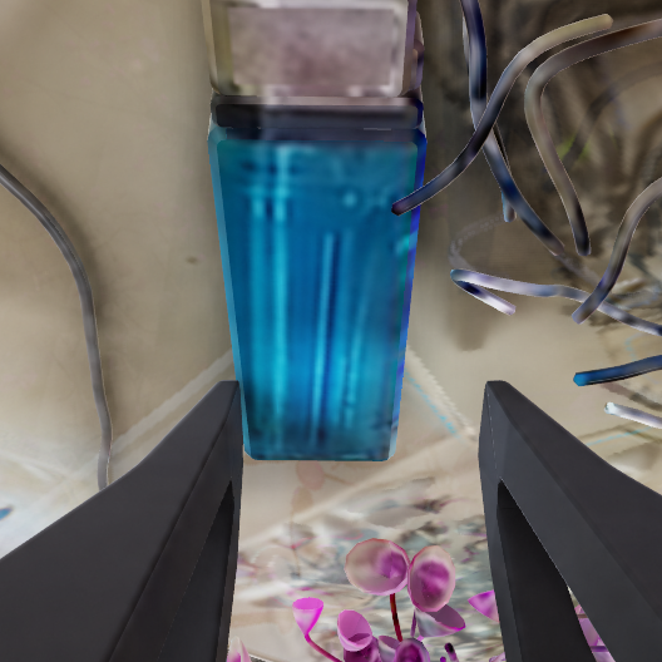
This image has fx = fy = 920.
Q: Estimate how far the flower sprig at 436,582 sits to the left or right of the gripper tips. Report lengths in cm. Tell me briefly.
A: 1.5 cm right, more or less.
Q: relative position of pixel 42,473 wrt fingertips in gripper coords
Report lengths in cm. Answer in a sentence.
A: It's 5.8 cm left, 3.4 cm down and 2.4 cm forward.
Q: Measure the gap from the fingertips to pixel 223,319. Report lengths in cm. Tell me briefly.
A: 2.5 cm away.
Q: Would a 3 cm advance of the TCP along its approach vector fall short of the flower sprig at 436,582? (Y/N)
A: N
